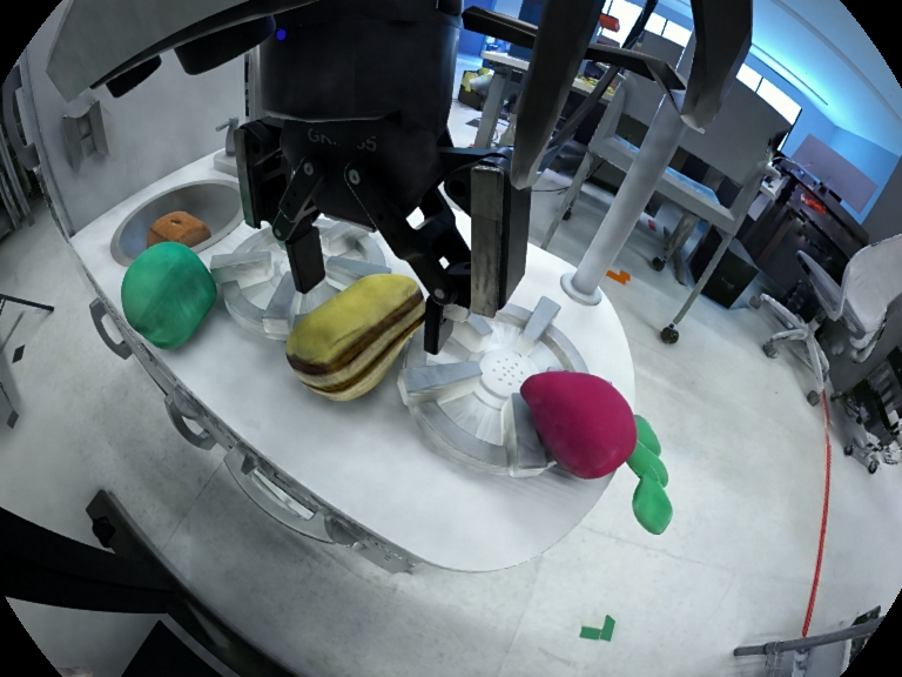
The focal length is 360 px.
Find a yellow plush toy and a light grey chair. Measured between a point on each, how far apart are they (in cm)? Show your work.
Yellow plush toy: at (365, 336), depth: about 17.8 cm
Light grey chair: at (840, 301), depth: about 80.5 cm
Offset across the image: about 162.7 cm
Depth offset = 80.5 - 17.8 = 62.7 cm
Distance = sqrt(offset across the image^2 + depth offset^2) = sqrt(162.7^2 + 62.7^2) = 174.4 cm
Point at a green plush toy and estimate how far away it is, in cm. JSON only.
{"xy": [160, 300], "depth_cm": 16.3}
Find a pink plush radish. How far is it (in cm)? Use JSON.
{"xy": [601, 415], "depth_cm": 15.8}
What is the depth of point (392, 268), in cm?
28.4
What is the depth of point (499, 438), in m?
0.204
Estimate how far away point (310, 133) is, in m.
0.121
